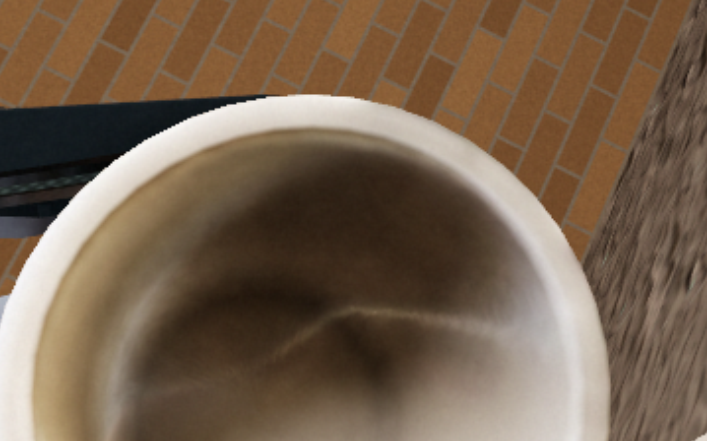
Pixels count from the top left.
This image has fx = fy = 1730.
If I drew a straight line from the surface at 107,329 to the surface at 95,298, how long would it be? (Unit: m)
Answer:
0.011 m
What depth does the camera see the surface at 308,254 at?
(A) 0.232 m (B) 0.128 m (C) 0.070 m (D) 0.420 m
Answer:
A
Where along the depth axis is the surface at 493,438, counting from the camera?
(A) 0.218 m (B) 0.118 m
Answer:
A
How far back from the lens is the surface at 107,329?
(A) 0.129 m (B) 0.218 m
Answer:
B
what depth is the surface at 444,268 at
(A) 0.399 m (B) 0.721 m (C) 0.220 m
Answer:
C
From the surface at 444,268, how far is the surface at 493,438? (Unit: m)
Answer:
0.022 m
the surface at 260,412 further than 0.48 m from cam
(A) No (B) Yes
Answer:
A
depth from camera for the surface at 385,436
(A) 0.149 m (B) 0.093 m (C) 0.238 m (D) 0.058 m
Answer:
C
